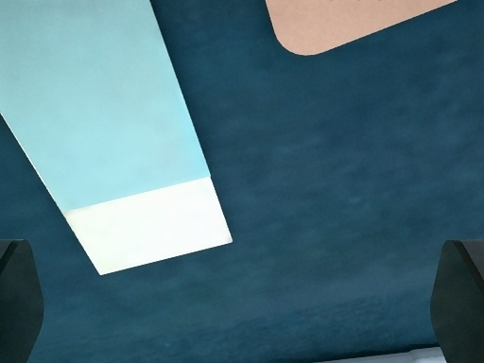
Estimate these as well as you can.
Seen from the wrist camera, pixel (359,276) is offset from the fingertips by 6.3 centimeters to the right.
Seen from the wrist camera, pixel (64,304) is offset from the fingertips by 8.6 centimeters to the left.
Seen from the wrist camera, pixel (365,325) is offset from the fingertips by 7.1 centimeters to the right.
The distance between the camera and pixel (64,304) comes out to 27.6 centimeters.
Depth-wise, along the approach, pixel (365,325) lies in front of the fingers by 14.4 centimeters.
